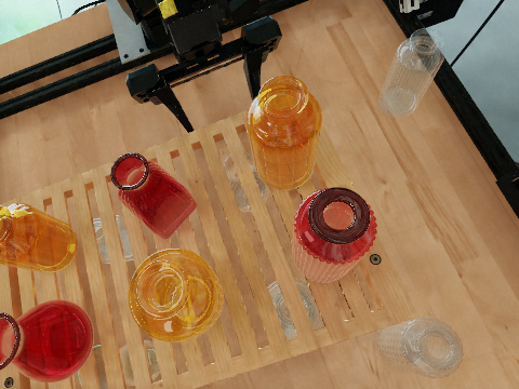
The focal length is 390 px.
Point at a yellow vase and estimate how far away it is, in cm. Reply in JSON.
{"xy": [177, 277], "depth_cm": 27.9}
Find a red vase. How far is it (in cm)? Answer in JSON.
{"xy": [69, 331], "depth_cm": 33.8}
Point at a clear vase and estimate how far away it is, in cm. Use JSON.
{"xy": [396, 101], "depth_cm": 53.1}
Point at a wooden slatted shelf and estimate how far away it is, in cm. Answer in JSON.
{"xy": [374, 264], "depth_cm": 35.1}
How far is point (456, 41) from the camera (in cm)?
139.6
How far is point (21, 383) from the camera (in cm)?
38.2
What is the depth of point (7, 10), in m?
1.95
